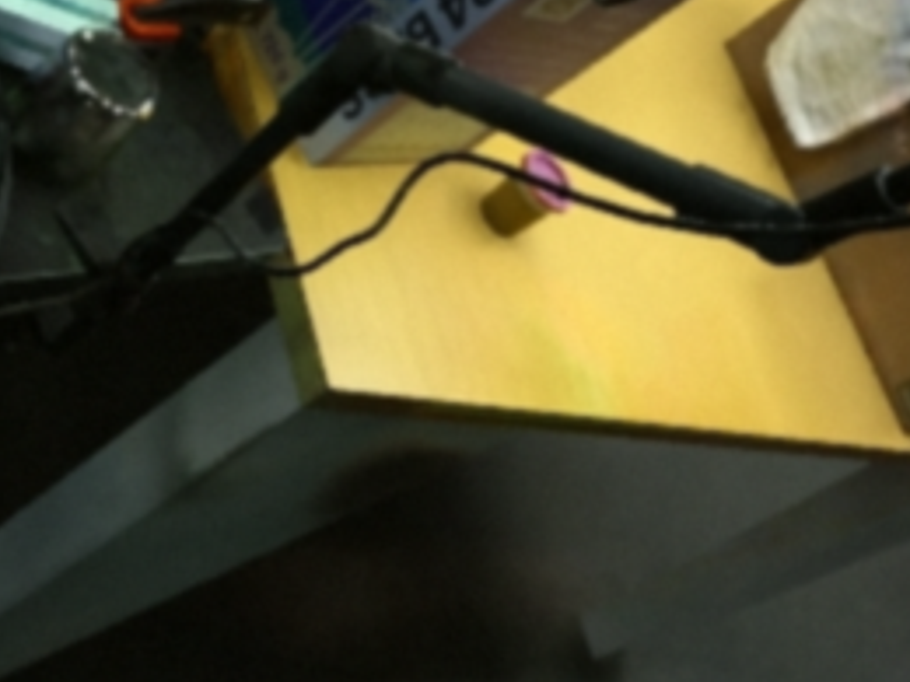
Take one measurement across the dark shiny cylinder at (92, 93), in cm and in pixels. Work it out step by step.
Physical size ~ 9.1 cm
Edges: (19, 167), (137, 49)
Apparent size = sqrt((137 - 19)**2 + (167 - 49)**2) = 167 px
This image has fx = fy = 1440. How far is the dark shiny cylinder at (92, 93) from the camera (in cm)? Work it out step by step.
Depth = focal length * physical size / apparent size = 1440 * 9.1 / 167 = 78.5 cm
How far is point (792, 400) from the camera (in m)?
1.281
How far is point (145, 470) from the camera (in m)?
1.031
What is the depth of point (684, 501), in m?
2.519
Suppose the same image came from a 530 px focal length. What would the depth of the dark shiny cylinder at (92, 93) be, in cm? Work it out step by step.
Depth = focal length * physical size / apparent size = 530 * 9.1 / 167 = 28.9 cm
